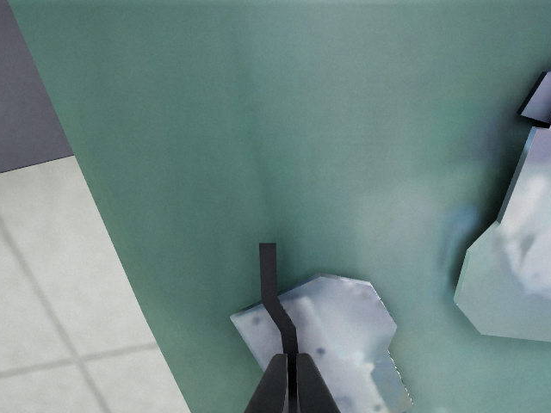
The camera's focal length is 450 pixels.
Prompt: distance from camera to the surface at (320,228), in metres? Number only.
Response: 0.099

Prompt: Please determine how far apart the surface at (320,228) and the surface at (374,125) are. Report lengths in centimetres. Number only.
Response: 2.6

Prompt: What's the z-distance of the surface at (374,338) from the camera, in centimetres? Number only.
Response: 10.9

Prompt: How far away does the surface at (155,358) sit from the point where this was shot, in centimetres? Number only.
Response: 108.5

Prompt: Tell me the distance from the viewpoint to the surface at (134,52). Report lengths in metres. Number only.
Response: 0.084

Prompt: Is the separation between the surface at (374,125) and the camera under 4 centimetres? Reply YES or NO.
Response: NO.

